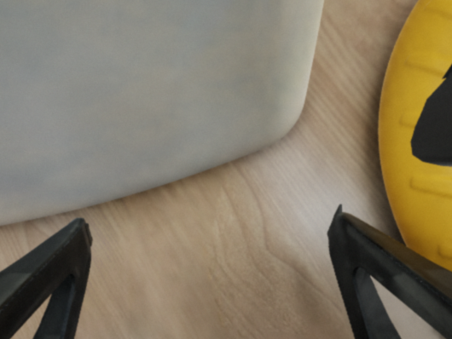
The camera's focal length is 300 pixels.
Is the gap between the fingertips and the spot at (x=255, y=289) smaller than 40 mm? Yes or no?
No
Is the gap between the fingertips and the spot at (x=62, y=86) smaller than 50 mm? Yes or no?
No
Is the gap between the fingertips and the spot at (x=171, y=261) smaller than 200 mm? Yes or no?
Yes
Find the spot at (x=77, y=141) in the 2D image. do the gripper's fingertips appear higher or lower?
Lower
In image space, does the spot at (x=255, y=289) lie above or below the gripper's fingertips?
Below
